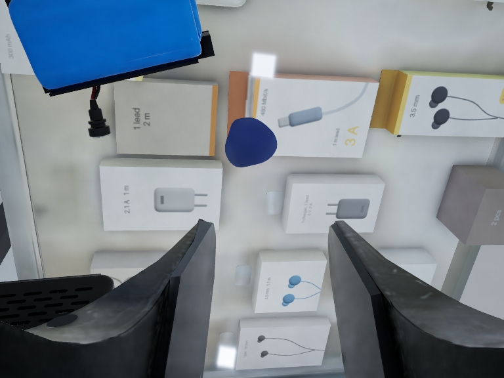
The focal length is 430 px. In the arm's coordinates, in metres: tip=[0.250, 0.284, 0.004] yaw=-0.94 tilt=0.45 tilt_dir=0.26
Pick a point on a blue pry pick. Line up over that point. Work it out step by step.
Blue pry pick: pixel (246, 147)
Spot straight below the gripper: (237, 127)
Offset right in the picture ≈ 0.005 m
Offset up in the picture ≈ -0.011 m
Picture right, in the arm's axes = (cos(yaw), sin(yaw)) = (cos(-0.94), sin(-0.94)) = (0.590, -0.808)
Picture up, in the arm's axes = (-sin(yaw), cos(yaw)) = (0.808, 0.590)
Move = offset right × picture right + offset up × picture up = 0.005 × (0.590, -0.808) + (-0.011) × (0.808, 0.590) = (-0.006, -0.011) m
New position = tip + move = (0.250, 0.284) + (-0.006, -0.011) = (0.244, 0.273) m
Distance to move = √((-0.006)² + (-0.011)²) = 0.013 m
Already lined up (within 0.02 m)? 0.013 < 0.02, so yes
